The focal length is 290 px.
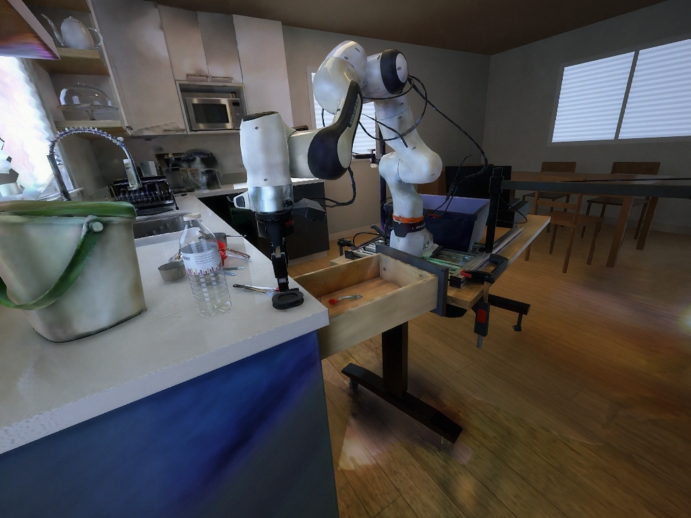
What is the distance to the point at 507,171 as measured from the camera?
4.795ft

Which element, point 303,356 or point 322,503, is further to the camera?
point 322,503

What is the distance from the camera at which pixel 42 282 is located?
18.55 inches

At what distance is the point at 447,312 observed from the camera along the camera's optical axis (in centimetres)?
97.2

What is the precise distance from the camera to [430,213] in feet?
3.675

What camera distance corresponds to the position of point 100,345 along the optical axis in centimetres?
50.6

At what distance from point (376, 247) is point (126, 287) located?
2.395ft

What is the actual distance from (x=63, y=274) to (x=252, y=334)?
301mm

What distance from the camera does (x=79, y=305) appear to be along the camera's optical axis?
50.9 cm

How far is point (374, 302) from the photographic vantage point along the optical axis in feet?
2.392

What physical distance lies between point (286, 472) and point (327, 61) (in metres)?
0.948

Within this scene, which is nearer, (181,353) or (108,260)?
(181,353)

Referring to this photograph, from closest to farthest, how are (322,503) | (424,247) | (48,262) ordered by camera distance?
(48,262)
(322,503)
(424,247)

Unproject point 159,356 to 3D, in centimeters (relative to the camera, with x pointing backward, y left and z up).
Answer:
(-46.8, 29.5, -15.5)

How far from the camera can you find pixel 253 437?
58.7cm

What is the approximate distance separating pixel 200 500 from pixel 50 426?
0.319 meters

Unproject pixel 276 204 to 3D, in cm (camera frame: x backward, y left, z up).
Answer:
(-56.0, 13.2, 10.3)

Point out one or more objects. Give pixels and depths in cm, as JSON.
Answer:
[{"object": "glass dome", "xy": [82, 98], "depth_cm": 170.5}, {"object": "clear water bottle", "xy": [196, 253], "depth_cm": 51.2}, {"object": "cake plate", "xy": [106, 107], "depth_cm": 179.0}]
